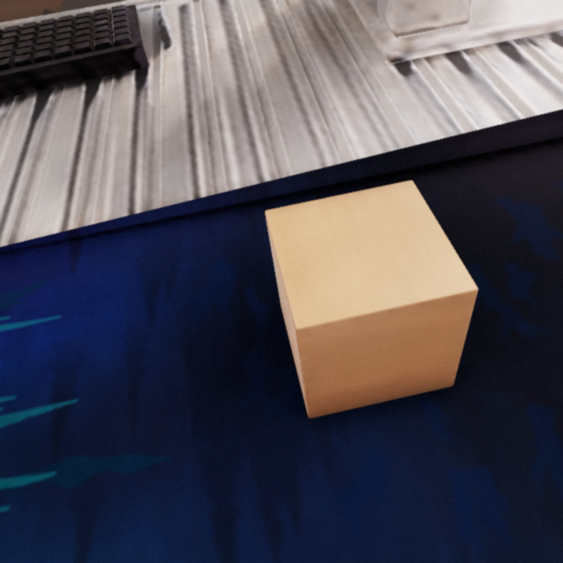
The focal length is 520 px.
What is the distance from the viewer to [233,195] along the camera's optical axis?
0.957ft

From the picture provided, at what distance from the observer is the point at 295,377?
0.717 ft

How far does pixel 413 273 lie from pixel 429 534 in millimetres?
87

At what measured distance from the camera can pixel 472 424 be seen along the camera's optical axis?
0.197 m

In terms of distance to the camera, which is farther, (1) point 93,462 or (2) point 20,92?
(2) point 20,92

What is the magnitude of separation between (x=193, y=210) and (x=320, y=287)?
14.1cm

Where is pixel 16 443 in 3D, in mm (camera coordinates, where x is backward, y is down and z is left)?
(-212, 66, 108)

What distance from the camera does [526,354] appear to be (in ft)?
0.703

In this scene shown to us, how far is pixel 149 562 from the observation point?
0.176 metres

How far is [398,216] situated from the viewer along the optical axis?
19.1 centimetres

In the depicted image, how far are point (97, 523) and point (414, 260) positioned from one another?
146 mm

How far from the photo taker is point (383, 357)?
0.183 meters

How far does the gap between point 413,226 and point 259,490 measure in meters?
0.110

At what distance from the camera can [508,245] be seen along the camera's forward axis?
255 millimetres

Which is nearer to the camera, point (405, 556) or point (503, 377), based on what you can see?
point (405, 556)

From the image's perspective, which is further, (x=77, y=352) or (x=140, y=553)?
(x=77, y=352)

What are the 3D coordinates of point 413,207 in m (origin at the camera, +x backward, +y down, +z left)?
(-0.193, -0.028, -0.049)
